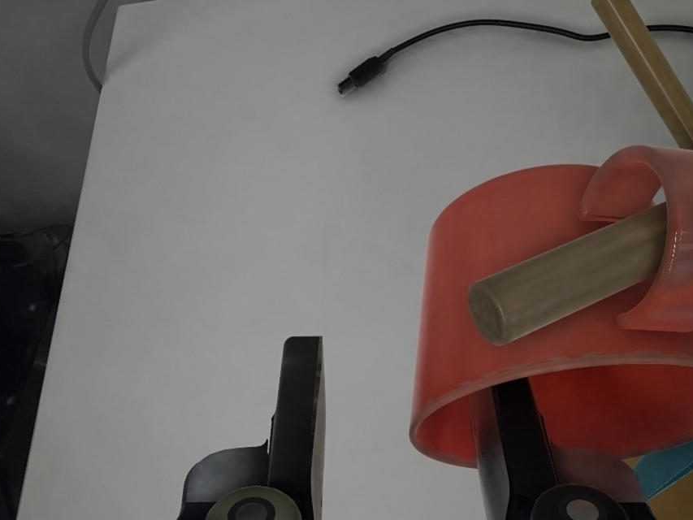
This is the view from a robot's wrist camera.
Question: Camera distance of the spot at pixel 57,381?
(A) 24.9 cm (B) 12.2 cm (C) 50.7 cm (D) 6.0 cm
Answer: (C)

Question: So how far away from us is the black cable at 360,78 in this picture?
(A) 83.0 cm (B) 52.7 cm
Answer: (B)

Question: Would the spot at pixel 118,318 be farther from the viewpoint than the wooden stand at 534,296?
(A) No (B) Yes
Answer: (B)

